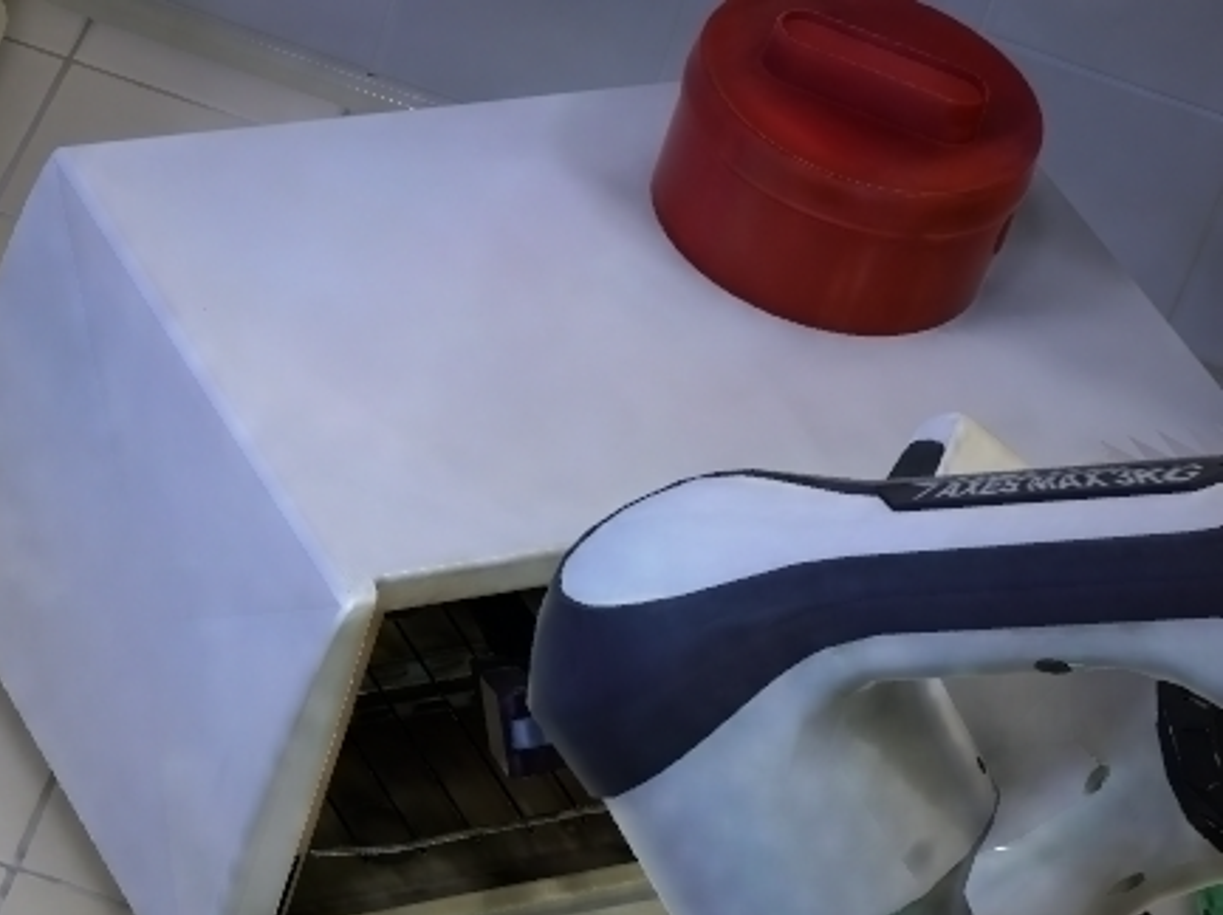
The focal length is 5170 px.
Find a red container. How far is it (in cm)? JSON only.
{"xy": [826, 193], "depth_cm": 167.4}
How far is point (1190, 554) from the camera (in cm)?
126.9
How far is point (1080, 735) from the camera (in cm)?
138.3
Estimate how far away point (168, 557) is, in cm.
164.4
